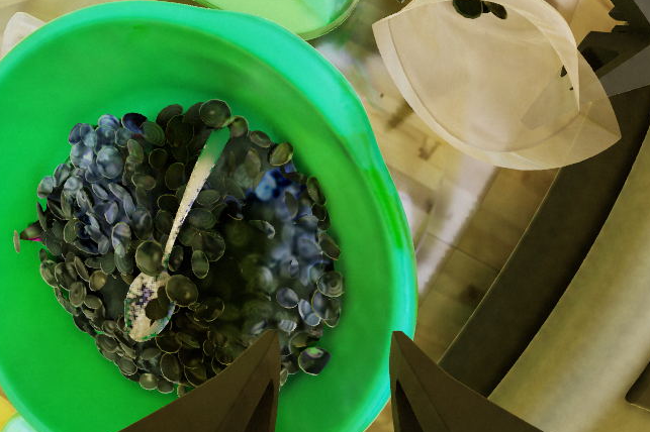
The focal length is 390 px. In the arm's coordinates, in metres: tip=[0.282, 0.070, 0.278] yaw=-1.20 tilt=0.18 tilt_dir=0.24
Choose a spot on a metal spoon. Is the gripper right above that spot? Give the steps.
Metal spoon: pixel (135, 327)
Spot straight below the gripper: (330, 212)
Gap right in the image ~ -0.147 m
Gap up in the image ~ -0.080 m
Image right, in the arm's axes = (cos(yaw), sin(yaw)) = (cos(-1.20), sin(-1.20)) = (0.362, -0.932)
Image up, in the arm's axes = (-sin(yaw), cos(yaw)) = (0.932, 0.362)
Move = gap right * image right + gap up * image up = -0.147 * (0.362, -0.932) + (-0.080) * (0.932, 0.362) = (-0.128, 0.108) m
New position = tip + move = (0.282, 0.070) + (-0.128, 0.108) = (0.154, 0.178) m
Distance to move = sqrt((-0.128)**2 + 0.108**2) = 0.167 m
Lined up (within 0.02 m)? 0.167 >= 0.02, so no
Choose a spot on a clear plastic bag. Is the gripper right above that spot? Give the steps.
Clear plastic bag: pixel (475, 70)
Spot straight below the gripper: (330, 212)
Gap right in the image ~ 0.074 m
Gap up in the image ~ 0.096 m
Image right, in the arm's axes = (cos(yaw), sin(yaw)) = (cos(-1.20), sin(-1.20)) = (0.362, -0.932)
Image up, in the arm's axes = (-sin(yaw), cos(yaw)) = (0.932, 0.362)
Move = gap right * image right + gap up * image up = 0.074 * (0.362, -0.932) + 0.096 * (0.932, 0.362) = (0.116, -0.034) m
New position = tip + move = (0.282, 0.070) + (0.116, -0.034) = (0.398, 0.036) m
Distance to move = sqrt(0.116**2 + (-0.034)**2) = 0.121 m
Lined up (within 0.02 m)? 0.121 >= 0.02, so no
